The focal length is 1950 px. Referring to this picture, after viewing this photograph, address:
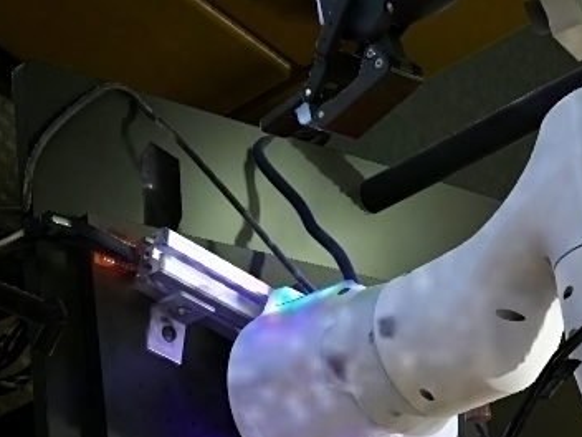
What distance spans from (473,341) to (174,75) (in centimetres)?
116.5

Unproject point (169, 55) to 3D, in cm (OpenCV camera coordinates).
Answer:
(-15.1, -20.3, 242.8)

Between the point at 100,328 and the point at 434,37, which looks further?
the point at 434,37

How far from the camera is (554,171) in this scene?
1320mm

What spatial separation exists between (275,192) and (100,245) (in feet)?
0.871

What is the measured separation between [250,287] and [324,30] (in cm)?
55.2

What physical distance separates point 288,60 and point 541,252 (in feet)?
3.662

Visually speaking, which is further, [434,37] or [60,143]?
[434,37]

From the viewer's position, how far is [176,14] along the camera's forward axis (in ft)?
7.758

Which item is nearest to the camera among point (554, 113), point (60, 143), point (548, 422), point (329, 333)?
point (554, 113)

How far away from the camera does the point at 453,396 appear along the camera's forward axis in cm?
139.3

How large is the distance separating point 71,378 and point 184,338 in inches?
4.46

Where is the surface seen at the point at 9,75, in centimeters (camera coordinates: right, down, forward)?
(-37.6, -19.1, 260.4)

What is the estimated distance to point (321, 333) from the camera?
1453mm

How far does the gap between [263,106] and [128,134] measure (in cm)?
86.0

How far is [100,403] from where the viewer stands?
147.7 cm

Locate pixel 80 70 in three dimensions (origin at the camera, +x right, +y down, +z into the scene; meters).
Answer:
(-0.267, -0.188, 2.474)

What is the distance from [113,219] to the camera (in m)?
1.549

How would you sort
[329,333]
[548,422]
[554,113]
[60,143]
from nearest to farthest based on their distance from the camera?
[554,113]
[329,333]
[60,143]
[548,422]

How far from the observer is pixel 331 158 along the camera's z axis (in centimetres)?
180.4

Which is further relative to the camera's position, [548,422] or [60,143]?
[548,422]

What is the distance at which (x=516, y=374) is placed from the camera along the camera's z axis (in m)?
1.375

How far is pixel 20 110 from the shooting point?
5.094 feet
